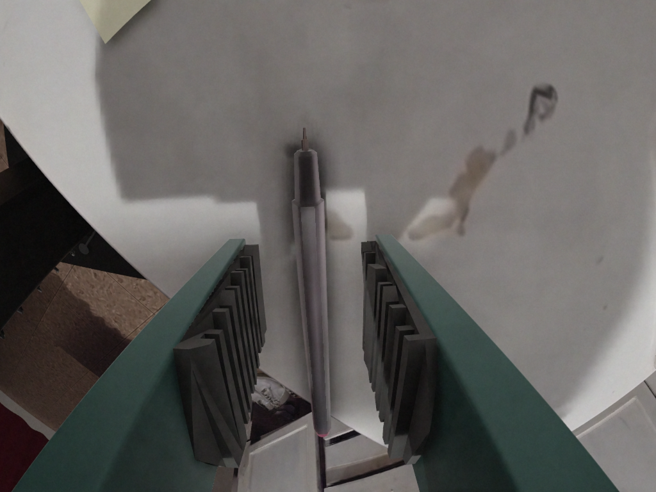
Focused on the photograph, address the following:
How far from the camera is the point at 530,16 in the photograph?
2.67 inches

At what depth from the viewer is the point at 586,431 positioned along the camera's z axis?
0.50 metres

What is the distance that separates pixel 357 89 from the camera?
8.1 cm

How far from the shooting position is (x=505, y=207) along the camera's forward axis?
0.10 m

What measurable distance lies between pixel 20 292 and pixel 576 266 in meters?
0.55

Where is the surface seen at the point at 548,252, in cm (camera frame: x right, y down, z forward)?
(8.5, 0.2, 11.0)

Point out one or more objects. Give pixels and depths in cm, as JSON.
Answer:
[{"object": "grey pen", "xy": [309, 261], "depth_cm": 9.7}]

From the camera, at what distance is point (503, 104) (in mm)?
82

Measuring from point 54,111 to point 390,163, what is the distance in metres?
0.11

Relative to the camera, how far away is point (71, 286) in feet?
3.63

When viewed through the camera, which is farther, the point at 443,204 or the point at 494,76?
the point at 443,204

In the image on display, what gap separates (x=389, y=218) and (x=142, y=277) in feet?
2.24

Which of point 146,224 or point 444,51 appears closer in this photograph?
point 444,51

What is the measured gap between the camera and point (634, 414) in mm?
438

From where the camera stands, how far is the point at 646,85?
0.07 m

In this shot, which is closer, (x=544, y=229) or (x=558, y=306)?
(x=544, y=229)

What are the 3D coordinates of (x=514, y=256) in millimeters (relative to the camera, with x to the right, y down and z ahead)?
(69, 4, 110)

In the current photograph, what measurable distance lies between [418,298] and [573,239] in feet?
0.34
